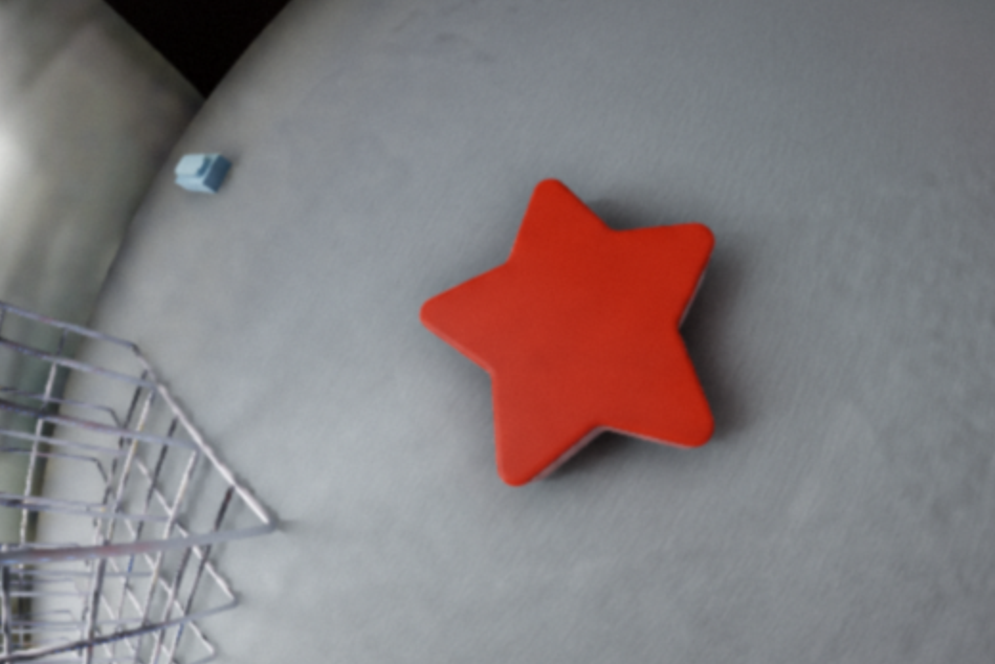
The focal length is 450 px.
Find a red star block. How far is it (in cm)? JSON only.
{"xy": [628, 366], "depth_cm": 7.5}
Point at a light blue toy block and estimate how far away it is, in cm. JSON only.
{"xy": [209, 177], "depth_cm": 15.3}
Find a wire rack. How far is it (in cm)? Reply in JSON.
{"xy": [16, 555], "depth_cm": 4.1}
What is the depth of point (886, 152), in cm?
7.7
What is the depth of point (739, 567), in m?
0.075
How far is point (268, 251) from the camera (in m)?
0.138
